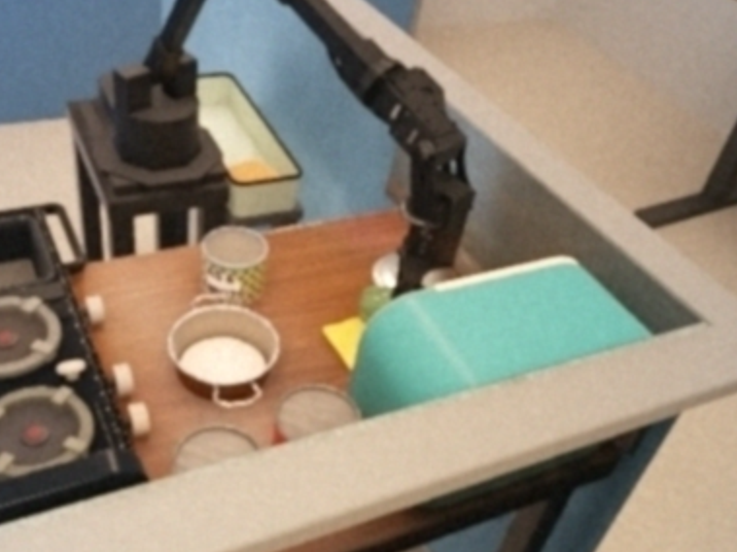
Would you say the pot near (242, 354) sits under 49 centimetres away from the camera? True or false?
false

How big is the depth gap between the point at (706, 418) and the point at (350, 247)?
about 88.7 centimetres

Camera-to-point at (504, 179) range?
about 80.8 centimetres

